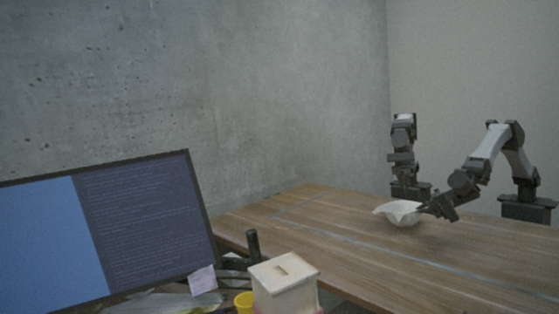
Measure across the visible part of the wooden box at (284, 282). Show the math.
Real size ≈ 17.7 cm
Edge pixels: (251, 282), (317, 282)
Size in pixels = 317 − 251 = 66 px
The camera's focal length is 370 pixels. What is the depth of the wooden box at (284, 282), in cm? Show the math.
Depth = focal length × real size ÷ size in pixels = 370 × 17.7 ÷ 66 = 99.2 cm
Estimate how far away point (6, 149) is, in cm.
115.1
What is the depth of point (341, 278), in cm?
105.5
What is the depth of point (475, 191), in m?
1.121
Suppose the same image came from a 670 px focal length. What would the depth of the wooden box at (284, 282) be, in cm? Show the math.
Depth = focal length × real size ÷ size in pixels = 670 × 17.7 ÷ 66 = 179.7 cm
